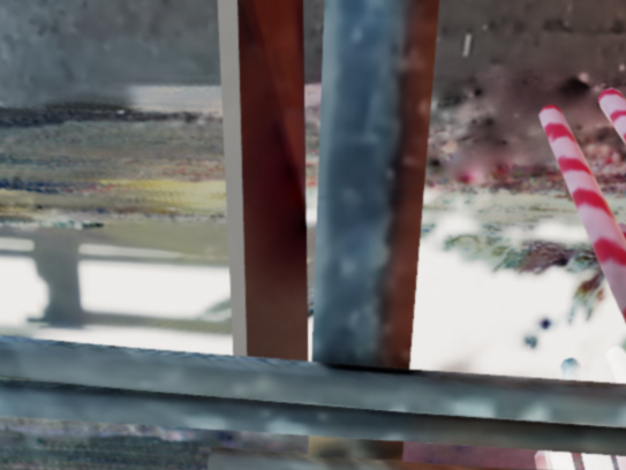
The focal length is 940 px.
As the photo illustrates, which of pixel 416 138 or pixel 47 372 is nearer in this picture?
pixel 416 138

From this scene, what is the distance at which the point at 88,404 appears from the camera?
0.249 meters

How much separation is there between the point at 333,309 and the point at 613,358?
1.273 ft

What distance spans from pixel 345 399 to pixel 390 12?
0.096 metres

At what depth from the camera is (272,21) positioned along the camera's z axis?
372 mm

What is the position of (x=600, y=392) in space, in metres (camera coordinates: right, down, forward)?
(0.071, 0.039, 0.231)

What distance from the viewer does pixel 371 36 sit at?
212 mm

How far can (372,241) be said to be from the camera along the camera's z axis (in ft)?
0.757

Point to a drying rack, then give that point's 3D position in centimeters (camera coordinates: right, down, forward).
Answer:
(360,163), at (1.1, -1.7, 22.3)

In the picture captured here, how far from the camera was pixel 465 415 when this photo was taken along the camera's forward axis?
0.778 feet

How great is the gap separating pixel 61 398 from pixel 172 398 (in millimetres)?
30

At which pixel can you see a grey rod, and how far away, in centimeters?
(427,396), 23.6 centimeters

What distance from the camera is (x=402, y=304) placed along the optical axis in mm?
239

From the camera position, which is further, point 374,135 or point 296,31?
point 296,31

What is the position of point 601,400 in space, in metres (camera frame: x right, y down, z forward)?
(0.072, 0.041, 0.231)

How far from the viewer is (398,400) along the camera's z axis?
237 mm

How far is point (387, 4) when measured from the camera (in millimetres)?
209

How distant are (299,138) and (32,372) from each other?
15.7 cm

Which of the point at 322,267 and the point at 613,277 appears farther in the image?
the point at 613,277
